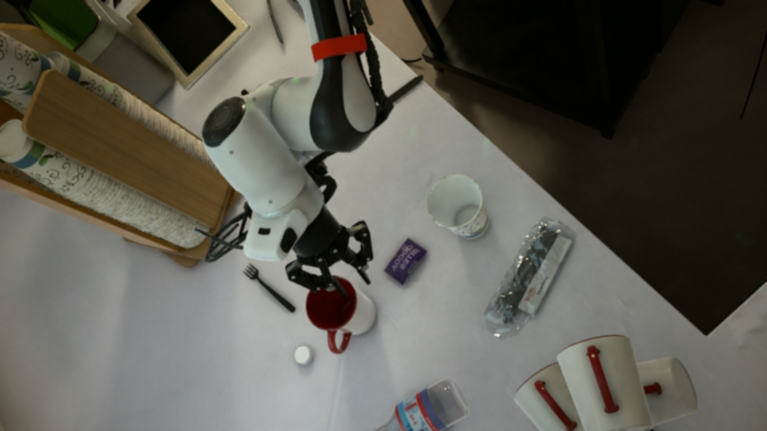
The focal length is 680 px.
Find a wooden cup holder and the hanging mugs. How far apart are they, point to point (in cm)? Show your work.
Wooden cup holder: at (182, 185), depth: about 117.6 cm
Hanging mugs: at (621, 385), depth: about 70.9 cm
Difference across the image: about 63.5 cm
Depth difference = 117.6 - 70.9 = 46.7 cm
Straight-line distance = sqrt(difference across the image^2 + depth difference^2) = sqrt(63.5^2 + 46.7^2) = 78.8 cm
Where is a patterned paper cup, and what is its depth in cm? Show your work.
Location: (457, 200)
Opposite edges: (448, 228), (474, 179)
Apparent size = sqrt((474 - 448)^2 + (228 - 179)^2) = 55 px
Actual size: about 8.4 cm
Depth = focal length * actual size / apparent size = 680 * 8.4 / 55 = 103.9 cm
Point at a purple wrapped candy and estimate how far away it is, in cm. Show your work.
Location: (395, 267)
Opposite edges: (393, 277), (417, 244)
Apparent size = sqrt((417 - 393)^2 + (277 - 244)^2) = 41 px
Actual size: about 6.9 cm
Depth = focal length * actual size / apparent size = 680 * 6.9 / 41 = 114.4 cm
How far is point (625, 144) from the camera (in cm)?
195.7
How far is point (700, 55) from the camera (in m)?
1.960
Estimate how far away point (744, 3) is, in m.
1.961
